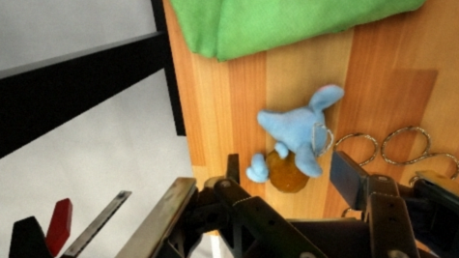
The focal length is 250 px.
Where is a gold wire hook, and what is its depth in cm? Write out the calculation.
Position in the image: (456, 159)
Edges: (384, 140), (458, 159)
Span in pixels = sqrt((458 - 384)^2 + (159 - 140)^2) = 76 px
Real span ≈ 5.9 cm
Distance from the camera = focal length * real span / span in pixels = 250 * 5.9 / 76 = 19.4 cm
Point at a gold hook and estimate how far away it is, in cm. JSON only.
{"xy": [359, 134], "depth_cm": 20.1}
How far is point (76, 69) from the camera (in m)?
0.39
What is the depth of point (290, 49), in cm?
18.2
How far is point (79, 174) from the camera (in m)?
1.15
